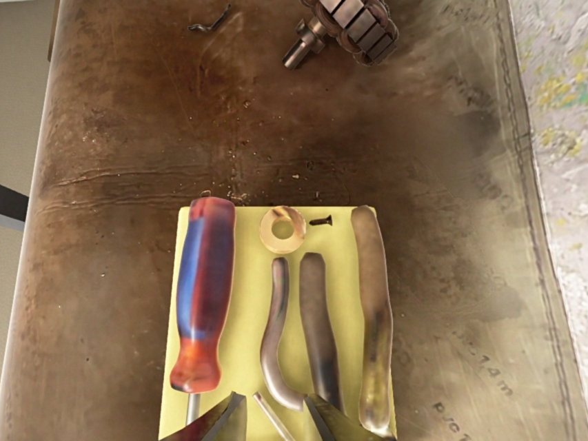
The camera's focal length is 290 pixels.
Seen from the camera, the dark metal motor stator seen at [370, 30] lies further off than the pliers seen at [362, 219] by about 6.3 cm.
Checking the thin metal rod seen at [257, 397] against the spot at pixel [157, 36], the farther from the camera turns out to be the spot at pixel [157, 36].
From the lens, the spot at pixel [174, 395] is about 15.2 cm away.
